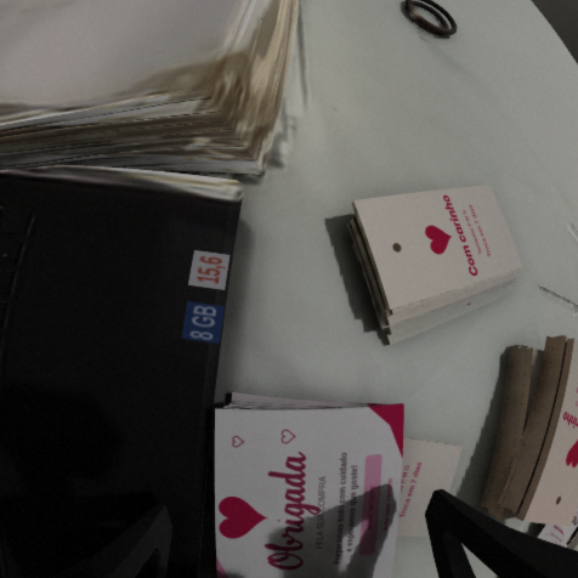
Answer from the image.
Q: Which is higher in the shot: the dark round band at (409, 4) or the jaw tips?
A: The dark round band at (409, 4)
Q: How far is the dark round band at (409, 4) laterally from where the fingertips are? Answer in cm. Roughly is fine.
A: Right by 11 cm
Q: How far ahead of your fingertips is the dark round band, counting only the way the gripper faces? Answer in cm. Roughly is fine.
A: 19 cm
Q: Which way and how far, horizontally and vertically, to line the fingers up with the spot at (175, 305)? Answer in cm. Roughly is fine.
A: Left by 5 cm, up by 6 cm
